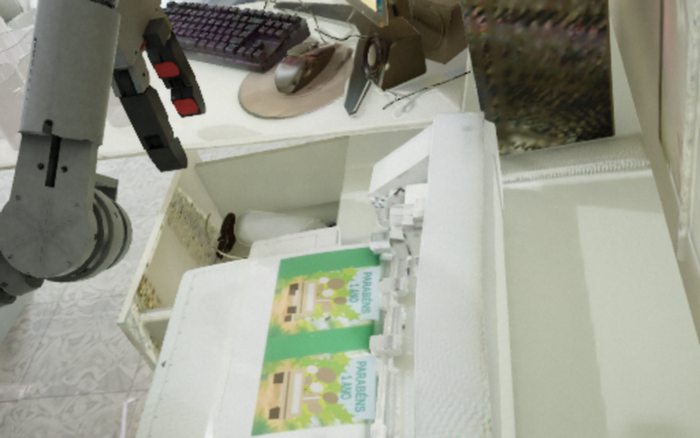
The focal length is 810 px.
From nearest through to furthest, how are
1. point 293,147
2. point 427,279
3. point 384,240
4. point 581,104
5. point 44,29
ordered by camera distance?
point 44,29, point 427,279, point 384,240, point 581,104, point 293,147

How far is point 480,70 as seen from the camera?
3.625ft

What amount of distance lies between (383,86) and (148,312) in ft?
1.616

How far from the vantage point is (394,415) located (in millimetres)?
883

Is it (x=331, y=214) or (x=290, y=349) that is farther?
(x=331, y=214)

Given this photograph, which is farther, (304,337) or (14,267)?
(304,337)

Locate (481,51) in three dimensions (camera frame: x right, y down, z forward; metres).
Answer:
(0.177, -0.225, 1.084)

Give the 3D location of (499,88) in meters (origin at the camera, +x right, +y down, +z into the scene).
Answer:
(0.209, -0.182, 1.125)

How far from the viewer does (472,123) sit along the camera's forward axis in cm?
107.4

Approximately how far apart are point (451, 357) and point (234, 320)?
0.374 m

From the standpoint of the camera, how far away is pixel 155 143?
1.143 m

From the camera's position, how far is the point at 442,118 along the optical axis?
1091 millimetres

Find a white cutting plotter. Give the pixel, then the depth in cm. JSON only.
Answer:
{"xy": [466, 285], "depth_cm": 85.9}

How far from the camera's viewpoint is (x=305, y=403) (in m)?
0.930

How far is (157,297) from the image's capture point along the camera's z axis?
1274 millimetres

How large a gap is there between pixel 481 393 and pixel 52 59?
0.493 metres

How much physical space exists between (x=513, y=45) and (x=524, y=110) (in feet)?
0.362

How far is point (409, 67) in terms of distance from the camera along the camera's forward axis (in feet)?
4.033
